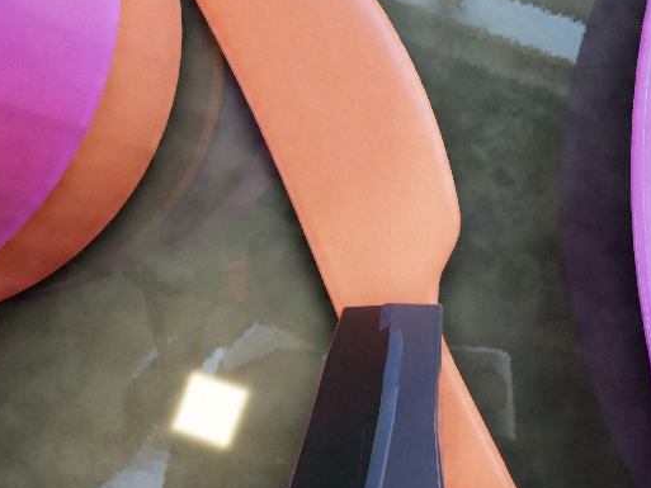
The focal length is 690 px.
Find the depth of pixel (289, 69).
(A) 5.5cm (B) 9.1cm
(B) 9.1cm
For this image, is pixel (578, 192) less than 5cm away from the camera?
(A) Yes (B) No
(B) No
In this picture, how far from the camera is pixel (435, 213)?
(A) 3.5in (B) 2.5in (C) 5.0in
(A) 3.5in
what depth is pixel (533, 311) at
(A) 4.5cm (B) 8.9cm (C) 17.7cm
(B) 8.9cm
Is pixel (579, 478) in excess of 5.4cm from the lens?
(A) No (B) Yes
(B) Yes
